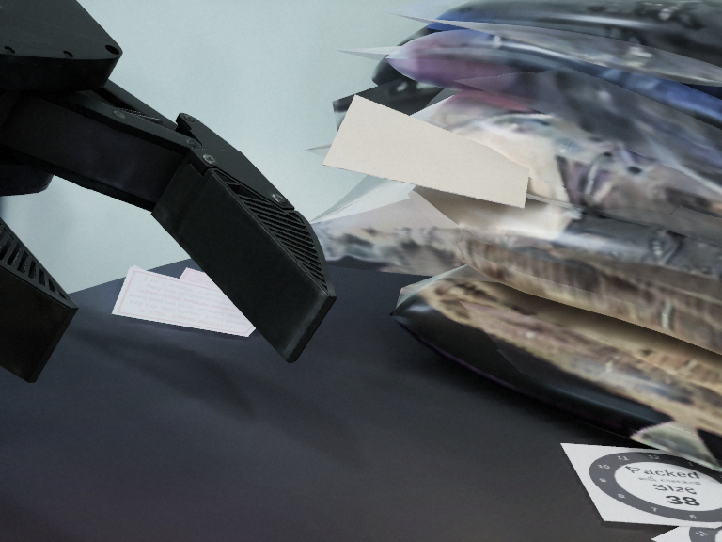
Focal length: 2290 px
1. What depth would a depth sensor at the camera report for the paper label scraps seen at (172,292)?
around 0.784 m
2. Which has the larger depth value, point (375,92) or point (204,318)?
point (375,92)
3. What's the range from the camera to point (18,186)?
around 0.719 m
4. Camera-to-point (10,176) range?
around 0.712 m
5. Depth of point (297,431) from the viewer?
around 0.701 m
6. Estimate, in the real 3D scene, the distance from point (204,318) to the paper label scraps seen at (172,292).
around 0.020 m
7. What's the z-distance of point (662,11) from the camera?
around 0.767 m
